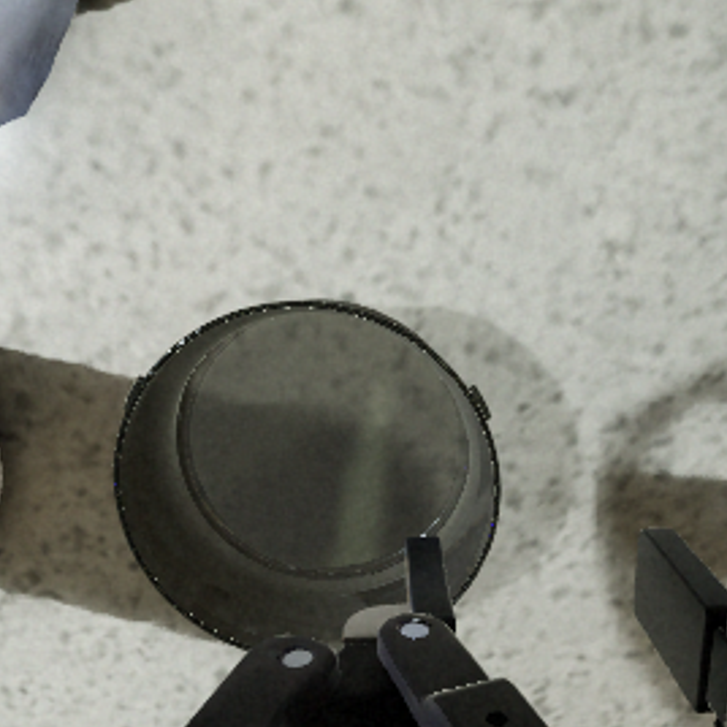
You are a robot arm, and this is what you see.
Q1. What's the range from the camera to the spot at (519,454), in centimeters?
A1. 25.7 centimeters

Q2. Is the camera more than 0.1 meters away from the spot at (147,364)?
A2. Yes

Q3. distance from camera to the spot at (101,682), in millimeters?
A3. 283 millimeters

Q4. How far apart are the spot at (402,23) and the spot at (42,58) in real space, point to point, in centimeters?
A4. 10.3 centimeters

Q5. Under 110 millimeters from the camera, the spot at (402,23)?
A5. No

